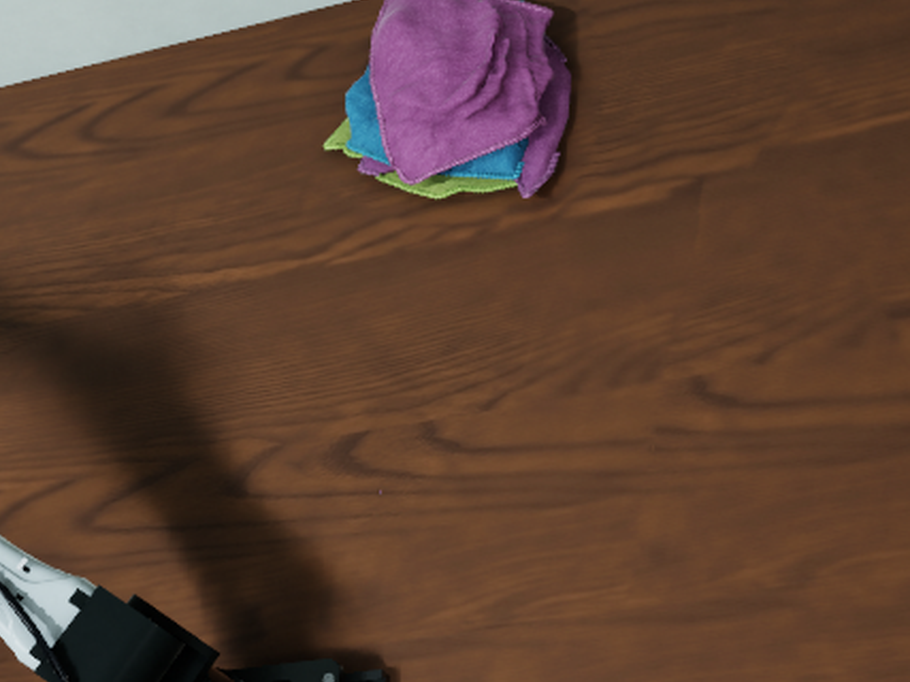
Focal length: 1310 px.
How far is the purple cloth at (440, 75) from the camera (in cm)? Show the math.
Real size ≈ 17.9 cm
Endpoints: (369, 75), (553, 75)
Size in the image = 553 − 369 = 184 px
Distance = focal length × real size ÷ size in the image = 1310 × 17.9 ÷ 184 = 127.4 cm
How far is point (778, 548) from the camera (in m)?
0.940
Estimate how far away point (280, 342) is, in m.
1.181
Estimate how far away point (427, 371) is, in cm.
111.5
